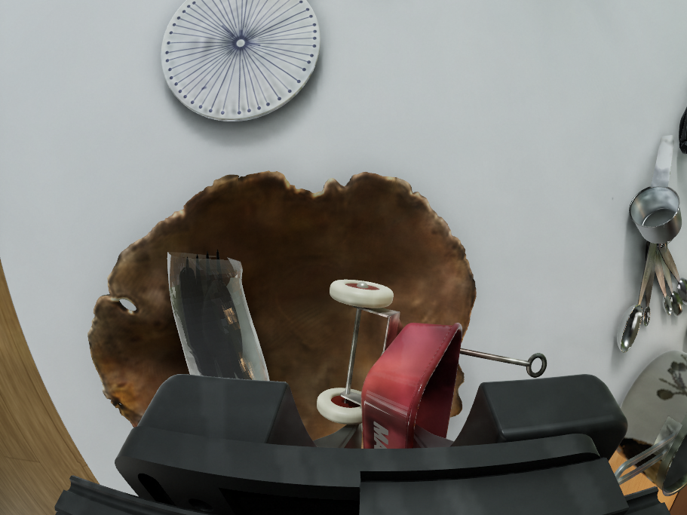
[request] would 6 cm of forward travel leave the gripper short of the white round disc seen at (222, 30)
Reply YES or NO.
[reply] YES
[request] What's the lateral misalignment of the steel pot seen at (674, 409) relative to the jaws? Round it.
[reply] 31 cm to the right, approximately.
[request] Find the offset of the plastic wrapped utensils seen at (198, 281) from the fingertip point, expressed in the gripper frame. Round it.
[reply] 9 cm to the left, 5 cm up and 4 cm forward, gripper frame.
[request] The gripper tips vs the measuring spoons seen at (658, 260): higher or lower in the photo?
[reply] The gripper tips are lower in the photo.
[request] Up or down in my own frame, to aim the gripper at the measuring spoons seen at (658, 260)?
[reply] For pointing at the measuring spoons seen at (658, 260), the required vertical shift in the tool frame is down.
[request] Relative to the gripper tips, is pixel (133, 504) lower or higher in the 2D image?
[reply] Pixel (133, 504) is lower in the 2D image.
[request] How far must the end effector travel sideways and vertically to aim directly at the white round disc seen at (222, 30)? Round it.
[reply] 10 cm to the left and 17 cm up, roughly.
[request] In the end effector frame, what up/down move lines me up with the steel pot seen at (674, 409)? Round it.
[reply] Move 14 cm down.
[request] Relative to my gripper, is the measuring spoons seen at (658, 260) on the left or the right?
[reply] Right, judging by the image.
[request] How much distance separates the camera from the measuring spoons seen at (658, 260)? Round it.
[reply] Maybe 34 cm.
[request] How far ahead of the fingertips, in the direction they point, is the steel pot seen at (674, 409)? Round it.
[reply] 10 cm ahead.
